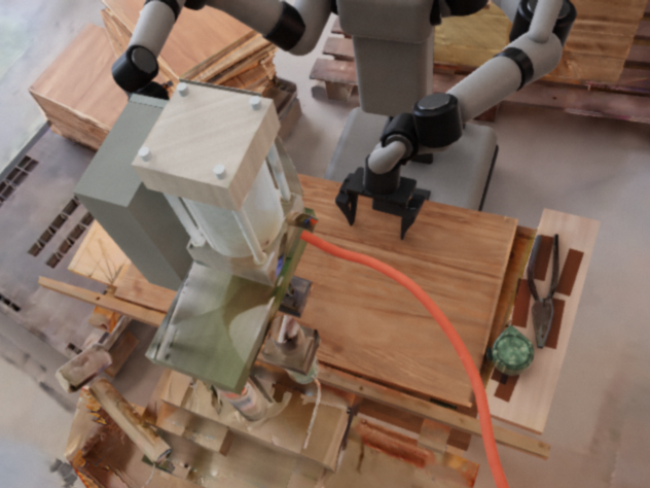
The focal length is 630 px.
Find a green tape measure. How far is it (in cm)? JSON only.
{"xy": [510, 347], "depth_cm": 92.0}
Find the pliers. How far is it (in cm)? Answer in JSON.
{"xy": [544, 306], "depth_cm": 96.1}
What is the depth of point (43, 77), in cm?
215.5
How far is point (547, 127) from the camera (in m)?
2.091
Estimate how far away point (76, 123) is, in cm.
214.7
